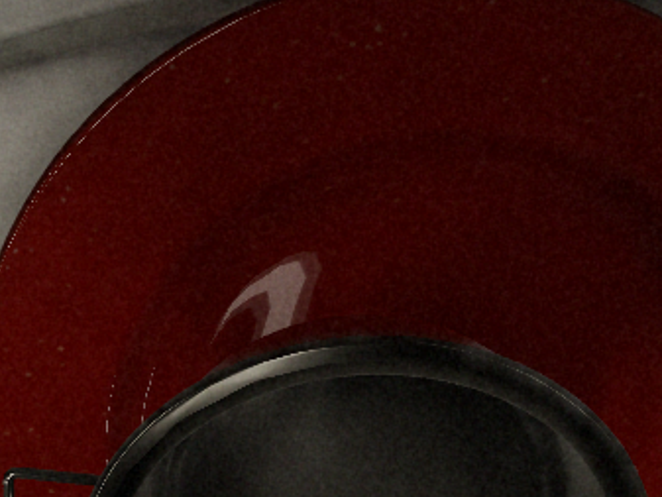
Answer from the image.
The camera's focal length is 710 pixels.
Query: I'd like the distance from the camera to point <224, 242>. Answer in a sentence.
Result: That's 17.0 centimeters.
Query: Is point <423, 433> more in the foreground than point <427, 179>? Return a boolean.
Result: True
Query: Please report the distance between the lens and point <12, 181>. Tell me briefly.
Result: Depth: 17.5 centimeters.
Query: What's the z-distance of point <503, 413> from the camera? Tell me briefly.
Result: Looks like 13.3 centimeters.
